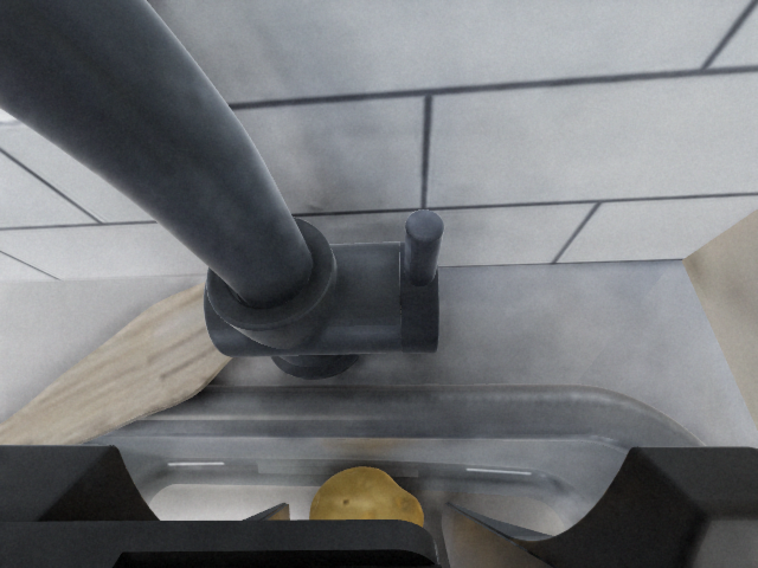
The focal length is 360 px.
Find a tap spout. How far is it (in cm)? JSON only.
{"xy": [111, 105], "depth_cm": 3.7}
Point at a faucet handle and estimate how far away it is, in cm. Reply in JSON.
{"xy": [419, 278], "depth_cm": 8.4}
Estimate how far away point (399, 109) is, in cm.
7.1
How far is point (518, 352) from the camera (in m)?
0.118
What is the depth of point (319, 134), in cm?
7.7
